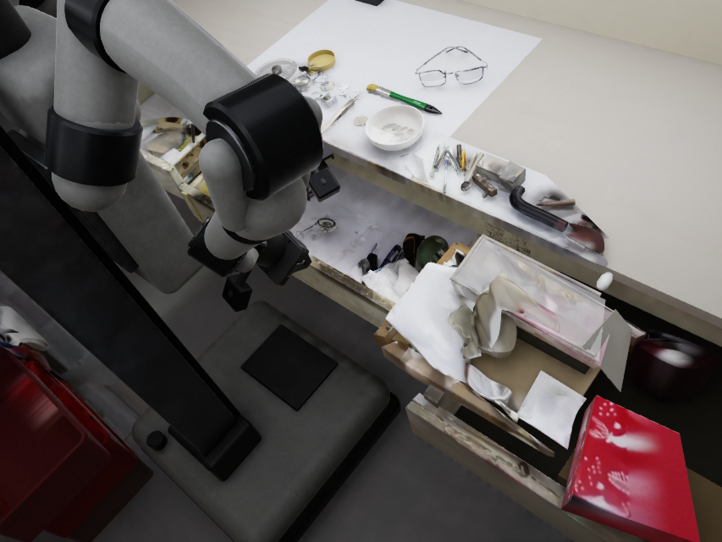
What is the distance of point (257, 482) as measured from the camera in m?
1.322

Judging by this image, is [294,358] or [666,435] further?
[294,358]

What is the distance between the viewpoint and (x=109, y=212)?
0.805 m

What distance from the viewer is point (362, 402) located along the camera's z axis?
139.0cm

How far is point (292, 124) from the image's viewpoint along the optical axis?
0.473m

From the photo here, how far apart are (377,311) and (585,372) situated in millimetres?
338

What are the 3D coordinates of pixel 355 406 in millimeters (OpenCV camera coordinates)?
(-14, 307, 1387)

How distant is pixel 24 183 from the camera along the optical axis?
73.2 centimetres

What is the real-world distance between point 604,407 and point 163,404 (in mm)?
750

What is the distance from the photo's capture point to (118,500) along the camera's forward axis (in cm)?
152.1

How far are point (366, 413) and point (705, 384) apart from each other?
0.708 metres

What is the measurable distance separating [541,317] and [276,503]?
0.766 m

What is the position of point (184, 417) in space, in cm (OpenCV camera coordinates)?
(-33.9, 28.3, 117.1)

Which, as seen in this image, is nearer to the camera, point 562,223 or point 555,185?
point 562,223

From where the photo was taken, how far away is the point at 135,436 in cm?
145.9

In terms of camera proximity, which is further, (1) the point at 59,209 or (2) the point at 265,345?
(2) the point at 265,345

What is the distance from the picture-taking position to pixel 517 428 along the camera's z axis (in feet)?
2.679
